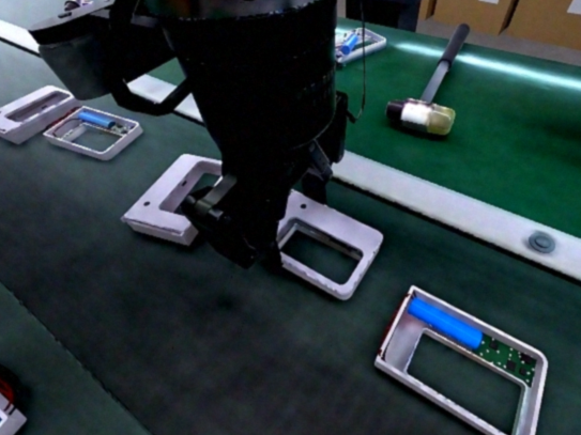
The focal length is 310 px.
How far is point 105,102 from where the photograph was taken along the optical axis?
47.1 cm

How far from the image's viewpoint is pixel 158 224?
0.286 metres

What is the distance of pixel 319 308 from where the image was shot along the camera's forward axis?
0.237 m

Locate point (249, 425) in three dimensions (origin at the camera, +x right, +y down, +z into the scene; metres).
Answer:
(-0.024, 0.134, 0.197)

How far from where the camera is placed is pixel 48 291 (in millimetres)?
284

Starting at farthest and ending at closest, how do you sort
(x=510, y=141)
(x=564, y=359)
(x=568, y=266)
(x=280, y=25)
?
(x=510, y=141) > (x=568, y=266) > (x=564, y=359) > (x=280, y=25)

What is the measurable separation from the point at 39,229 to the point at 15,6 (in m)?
0.732

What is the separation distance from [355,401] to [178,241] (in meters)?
0.200

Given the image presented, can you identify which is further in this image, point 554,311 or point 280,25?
point 554,311

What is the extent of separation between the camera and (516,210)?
0.258 meters

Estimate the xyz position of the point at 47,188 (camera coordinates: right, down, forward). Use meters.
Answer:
(-0.261, -0.031, 0.369)

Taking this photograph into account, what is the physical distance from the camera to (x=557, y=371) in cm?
18.3

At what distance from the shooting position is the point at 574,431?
0.164 meters

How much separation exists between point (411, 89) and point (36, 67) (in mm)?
607

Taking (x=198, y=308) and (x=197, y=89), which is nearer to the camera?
(x=197, y=89)

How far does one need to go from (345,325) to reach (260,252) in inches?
3.31

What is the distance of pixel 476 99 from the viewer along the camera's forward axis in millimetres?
363
